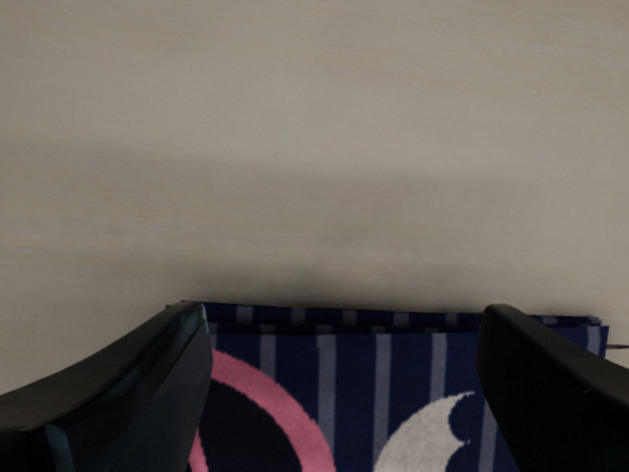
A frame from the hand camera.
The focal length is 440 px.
Question: Find the distance between the surface at [600, 160] and the camera.
Answer: Around 0.217 meters.

Question: Say the depth of the surface at [451, 390].
Answer: Roughly 0.206 meters from the viewpoint.

Question: Please tell me the depth of the surface at [421, 168] as seen from the camera.
Answer: That's 0.215 meters.

Question: The surface at [149, 390] vs the surface at [52, 16], which is nearer the lens?
Answer: Should be the surface at [149, 390].

Question: Judging from the image, how far is the surface at [52, 16] from the surface at [421, 168]?
Answer: Somewhere around 0.180 meters.

Question: Depth estimate for the surface at [105, 153], please.
Answer: Estimated at 0.209 meters.

Question: The surface at [19, 428] is how far from the camera?
Answer: 0.057 meters.

Question: Measure the straight-line distance from the surface at [149, 390] to the surface at [105, 153].
Answer: That's roughly 0.158 meters.

